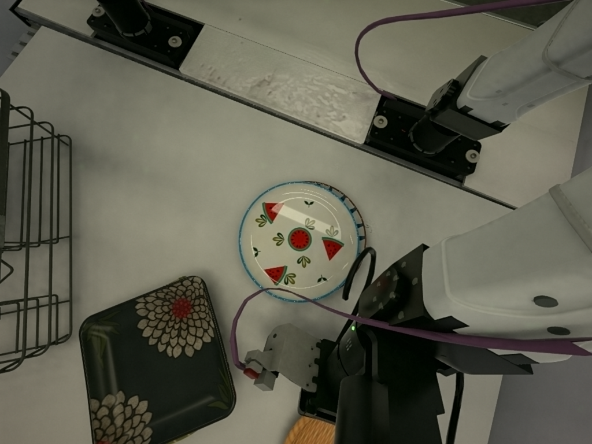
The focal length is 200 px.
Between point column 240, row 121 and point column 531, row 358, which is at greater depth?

point column 240, row 121

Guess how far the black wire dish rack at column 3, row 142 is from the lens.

27.4 centimeters

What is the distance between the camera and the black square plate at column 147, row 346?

30.1 centimeters

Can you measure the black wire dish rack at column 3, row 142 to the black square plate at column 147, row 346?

34.6 centimeters

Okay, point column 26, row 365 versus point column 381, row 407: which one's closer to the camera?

point column 381, row 407

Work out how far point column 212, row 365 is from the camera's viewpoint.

29.1 centimeters

